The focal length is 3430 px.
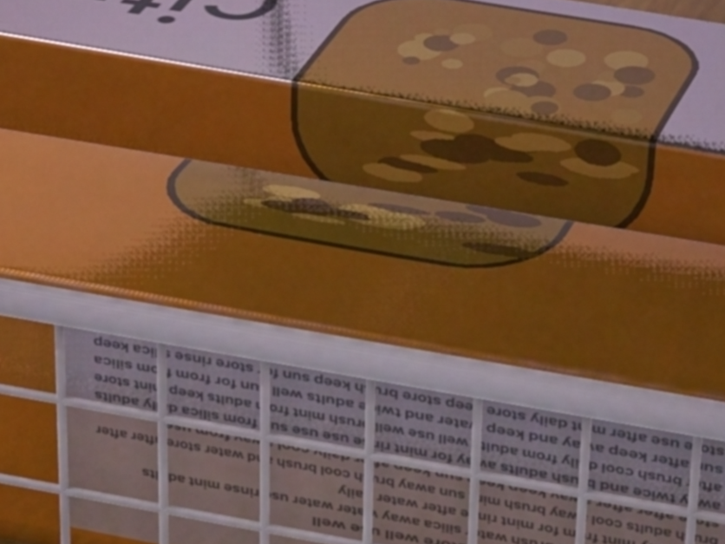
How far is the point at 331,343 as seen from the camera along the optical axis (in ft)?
1.288

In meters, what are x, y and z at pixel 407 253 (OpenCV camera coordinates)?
(0.006, -0.002, 0.461)

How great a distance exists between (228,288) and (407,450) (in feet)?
0.105

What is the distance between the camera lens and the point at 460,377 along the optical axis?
388mm

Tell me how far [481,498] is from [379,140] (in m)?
0.087

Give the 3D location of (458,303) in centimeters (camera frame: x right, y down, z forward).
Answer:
(1.3, 0.4, 45.0)

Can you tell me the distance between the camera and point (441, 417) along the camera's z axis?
0.445m

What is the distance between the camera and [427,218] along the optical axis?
0.470 metres

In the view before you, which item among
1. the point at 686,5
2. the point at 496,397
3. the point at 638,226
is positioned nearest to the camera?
the point at 496,397

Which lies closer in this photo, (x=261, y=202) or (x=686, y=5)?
(x=261, y=202)

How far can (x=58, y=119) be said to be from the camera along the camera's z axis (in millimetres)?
538

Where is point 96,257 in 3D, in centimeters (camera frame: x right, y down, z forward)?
(-3.6, -0.2, 45.9)

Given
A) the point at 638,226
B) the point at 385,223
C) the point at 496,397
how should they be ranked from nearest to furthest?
the point at 496,397
the point at 385,223
the point at 638,226

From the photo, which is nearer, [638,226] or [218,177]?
[218,177]

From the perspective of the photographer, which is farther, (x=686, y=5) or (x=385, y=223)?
(x=686, y=5)

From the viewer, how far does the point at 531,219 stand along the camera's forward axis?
47.1 cm

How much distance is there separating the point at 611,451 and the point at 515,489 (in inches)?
0.59

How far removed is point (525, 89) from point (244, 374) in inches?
3.46

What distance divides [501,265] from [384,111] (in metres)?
0.065

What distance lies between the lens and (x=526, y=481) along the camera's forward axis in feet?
1.293

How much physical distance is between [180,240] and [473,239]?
40 millimetres

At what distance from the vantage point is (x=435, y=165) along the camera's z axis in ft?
1.700

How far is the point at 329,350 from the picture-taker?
392 mm
